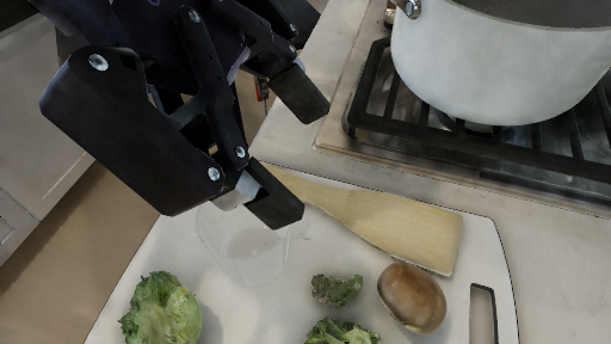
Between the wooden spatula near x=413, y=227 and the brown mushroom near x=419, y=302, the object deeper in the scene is the wooden spatula.
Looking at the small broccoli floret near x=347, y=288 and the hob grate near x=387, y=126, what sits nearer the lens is the small broccoli floret.
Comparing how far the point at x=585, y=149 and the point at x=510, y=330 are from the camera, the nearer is the point at x=510, y=330.
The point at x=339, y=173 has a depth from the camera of 36.2 cm.
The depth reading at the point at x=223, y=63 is 15.4 cm.
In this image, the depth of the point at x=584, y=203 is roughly 33.2 cm.
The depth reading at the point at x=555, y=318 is 27.5 cm.
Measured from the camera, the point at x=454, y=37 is 27.2 cm away.
